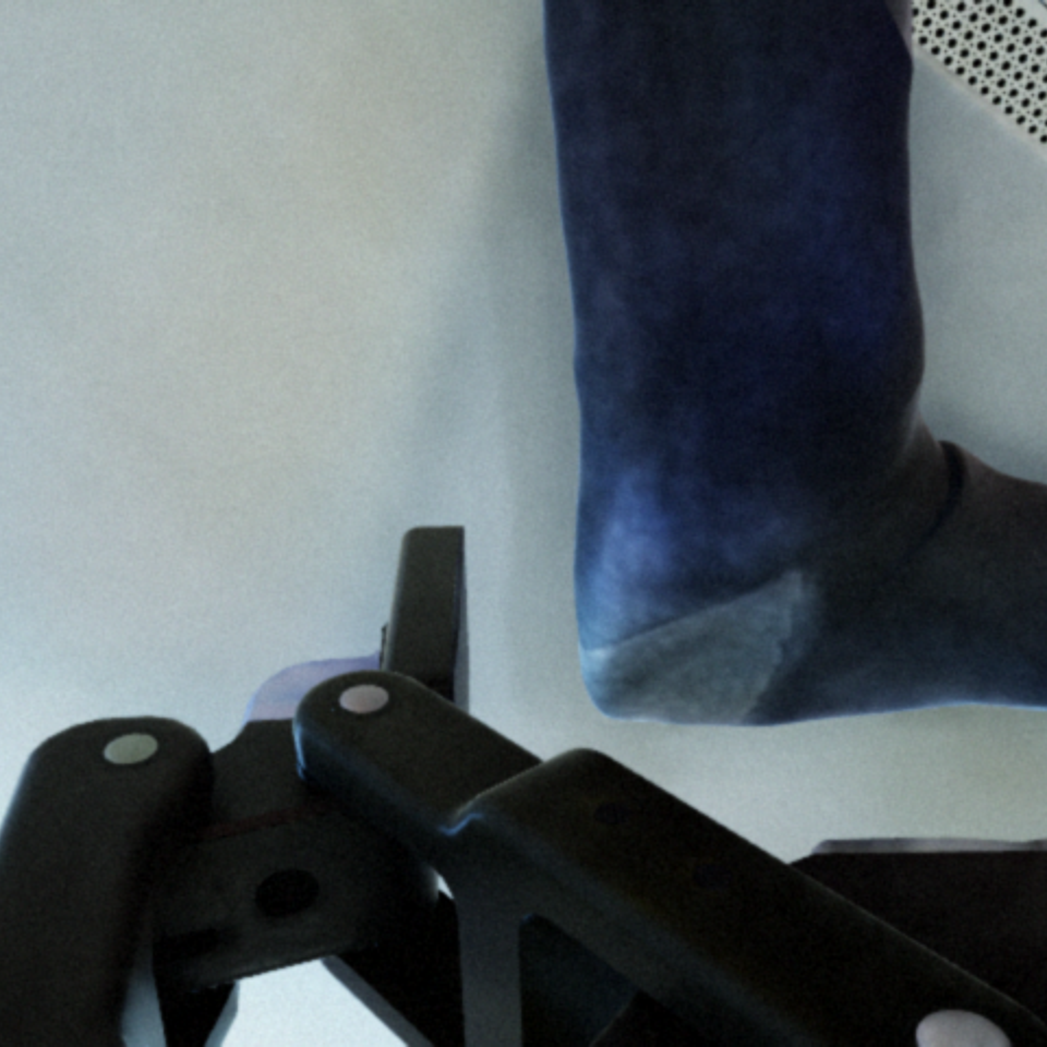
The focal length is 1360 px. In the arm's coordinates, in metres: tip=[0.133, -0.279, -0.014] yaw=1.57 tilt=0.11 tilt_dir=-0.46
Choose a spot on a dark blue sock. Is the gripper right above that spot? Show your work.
Dark blue sock: pixel (755, 123)
Where the gripper would land: (766, 361)
Error right in the image: about -0.004 m
Error up in the image: about 0.038 m
Image right, in the arm's axes = (cos(yaw), sin(yaw)) = (cos(1.57), sin(1.57)) = (0.001, 1.000)
Image up, in the arm's axes = (-sin(yaw), cos(yaw)) = (-1.000, 0.001)
Move = error right * image right + error up * image up = -0.004 * (0.001, 1.000) + 0.038 * (-1.000, 0.001) = (-0.038, -0.004) m
Goal = tip + move = (0.133, -0.279) + (-0.038, -0.004) = (0.095, -0.283) m
Distance to move = sqrt((-0.038)^2 + (-0.004)^2) = 0.038 m
Lined up (within 0.02 m)? 0.038 >= 0.02, so no
